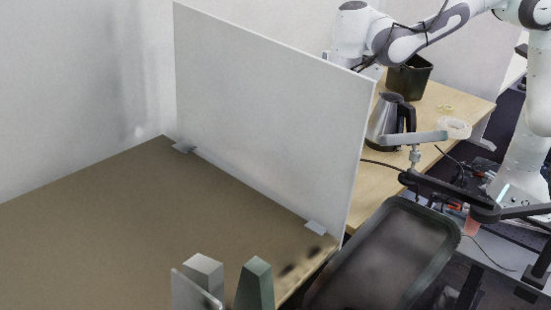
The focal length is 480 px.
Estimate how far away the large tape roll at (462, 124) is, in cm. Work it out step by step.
True size ≈ 13.0 cm
Edge pixels: (436, 123), (470, 132)
Size in pixels = √((470 − 436)² + (132 − 123)²) = 35 px
Distance = focal length × true size ÷ size in pixels = 480 × 13.0 ÷ 35 = 178.3 cm
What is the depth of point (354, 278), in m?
1.112
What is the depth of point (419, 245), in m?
1.019
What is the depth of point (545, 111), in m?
1.333
